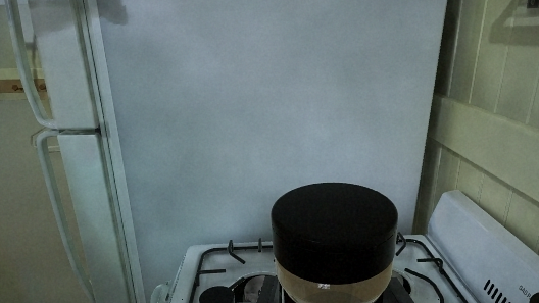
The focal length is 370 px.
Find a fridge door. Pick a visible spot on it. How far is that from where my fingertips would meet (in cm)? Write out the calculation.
Where the fingertips would meet: pixel (330, 294), depth ≈ 18.1 cm
Fridge door: pixel (92, 170), depth ≈ 72.2 cm
Ahead = object depth - fingertip depth = 72.2 - 18.1 = 54.1 cm
Right of the fingertips ≈ -42.9 cm
Down from the fingertips ≈ -6.6 cm
Total distance = √(ahead² + right² + down²) = √(54.1² + (-42.9)² + (-6.6)²) = 69.4 cm
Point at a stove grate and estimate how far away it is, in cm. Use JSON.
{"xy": [196, 284], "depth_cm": 64.7}
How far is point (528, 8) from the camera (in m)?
0.592
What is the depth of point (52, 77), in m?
0.651
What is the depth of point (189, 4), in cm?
64.4
